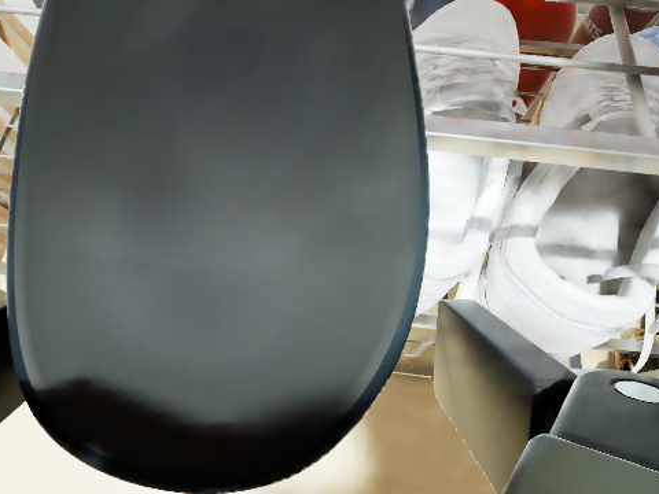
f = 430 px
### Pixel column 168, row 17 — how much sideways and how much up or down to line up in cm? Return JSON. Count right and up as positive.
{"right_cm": -1.8, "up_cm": 7.4}

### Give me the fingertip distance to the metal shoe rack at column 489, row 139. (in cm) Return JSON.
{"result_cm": 8.7}

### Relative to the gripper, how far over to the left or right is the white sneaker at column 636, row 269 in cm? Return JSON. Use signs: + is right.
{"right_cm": 19.5}

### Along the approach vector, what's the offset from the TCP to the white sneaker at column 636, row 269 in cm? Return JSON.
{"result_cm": 12.3}

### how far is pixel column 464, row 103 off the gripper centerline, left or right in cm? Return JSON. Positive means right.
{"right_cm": 10.7}

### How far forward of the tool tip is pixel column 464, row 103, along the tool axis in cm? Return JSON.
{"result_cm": 14.8}

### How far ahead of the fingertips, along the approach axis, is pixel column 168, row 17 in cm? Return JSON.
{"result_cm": 1.3}

